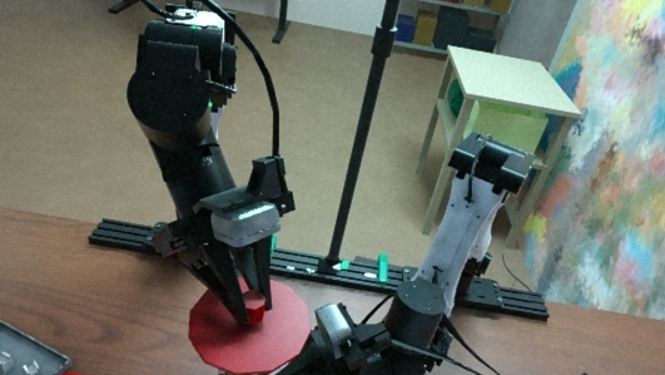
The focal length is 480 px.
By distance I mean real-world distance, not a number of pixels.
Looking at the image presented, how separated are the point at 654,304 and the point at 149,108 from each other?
153.0 cm

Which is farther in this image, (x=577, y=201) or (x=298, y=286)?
(x=577, y=201)

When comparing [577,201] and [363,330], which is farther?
[577,201]

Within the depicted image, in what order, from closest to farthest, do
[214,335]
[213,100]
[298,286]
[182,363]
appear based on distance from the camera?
[214,335], [213,100], [182,363], [298,286]

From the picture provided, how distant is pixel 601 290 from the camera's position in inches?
64.37

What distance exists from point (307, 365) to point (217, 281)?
5.35 inches

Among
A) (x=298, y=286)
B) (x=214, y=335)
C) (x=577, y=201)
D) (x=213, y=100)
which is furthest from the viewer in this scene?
(x=577, y=201)

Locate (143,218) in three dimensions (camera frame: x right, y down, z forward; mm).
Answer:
(-818, 136, 2128)

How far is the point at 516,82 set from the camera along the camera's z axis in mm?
2098

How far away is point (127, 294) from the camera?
2.819 ft

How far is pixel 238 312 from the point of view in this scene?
1.392ft

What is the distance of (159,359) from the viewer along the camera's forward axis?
76.5cm

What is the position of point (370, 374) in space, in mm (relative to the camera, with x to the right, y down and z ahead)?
(40, 200, 516)

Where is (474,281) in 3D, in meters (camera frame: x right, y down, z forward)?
(0.289, 0.192, 0.976)

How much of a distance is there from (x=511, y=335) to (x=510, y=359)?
5.8 cm

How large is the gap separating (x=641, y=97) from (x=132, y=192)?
210.2cm

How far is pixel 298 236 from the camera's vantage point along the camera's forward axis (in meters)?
2.182

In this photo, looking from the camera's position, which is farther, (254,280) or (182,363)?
(182,363)

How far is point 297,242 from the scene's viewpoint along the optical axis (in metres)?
2.146

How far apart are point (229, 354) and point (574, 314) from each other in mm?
818

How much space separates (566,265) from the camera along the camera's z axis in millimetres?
1891

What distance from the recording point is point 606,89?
1.810 meters

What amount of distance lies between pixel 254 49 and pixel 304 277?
64.7 cm
